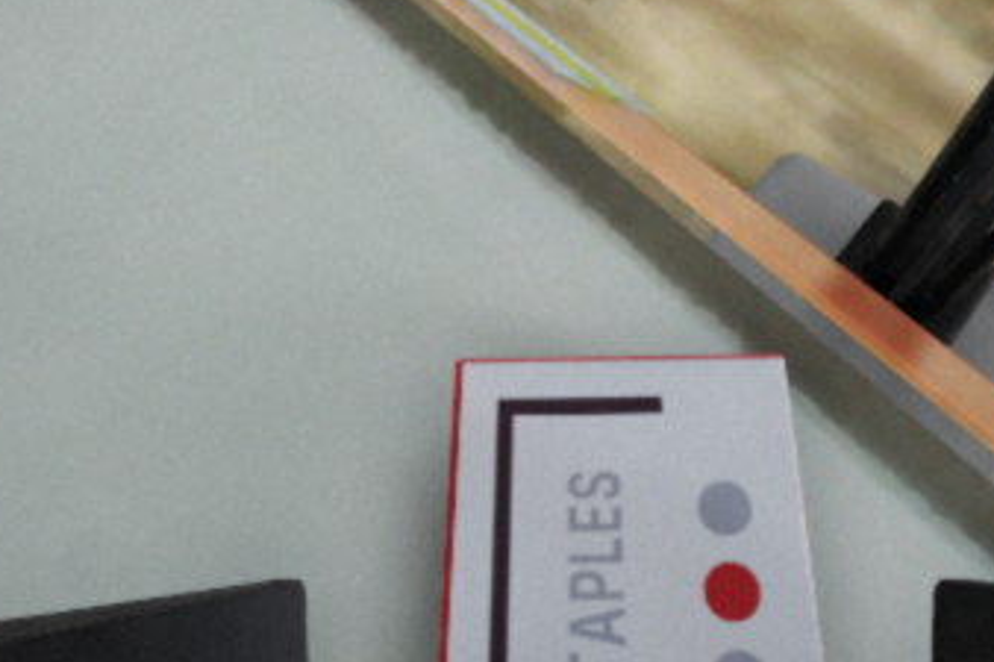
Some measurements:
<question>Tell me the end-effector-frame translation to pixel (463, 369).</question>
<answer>18 millimetres left / 23 millimetres up / 20 millimetres forward.</answer>
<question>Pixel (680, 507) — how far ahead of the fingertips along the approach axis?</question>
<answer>11 millimetres.</answer>
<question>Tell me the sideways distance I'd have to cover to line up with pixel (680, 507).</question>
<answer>7 millimetres right.</answer>
